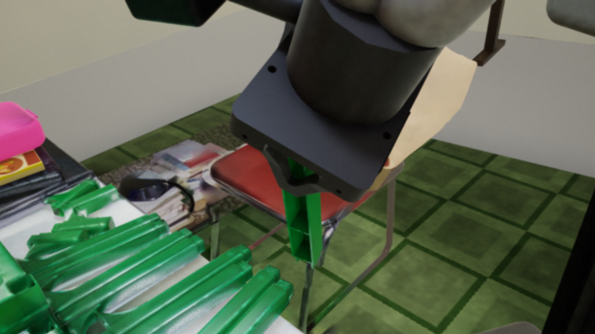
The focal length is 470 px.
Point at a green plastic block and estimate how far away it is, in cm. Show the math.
Pixel: (302, 248)
Opposite edges: (288, 229), (321, 226)
Size in the image = √((321 − 288)² + (229 − 226)²) = 33 px
Physical size ≈ 2.5 cm
Distance = focal length × physical size ÷ size in the image = 470 × 2.5 ÷ 33 = 35.6 cm
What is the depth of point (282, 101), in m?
0.20
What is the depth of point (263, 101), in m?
0.19
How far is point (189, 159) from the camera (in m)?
1.36
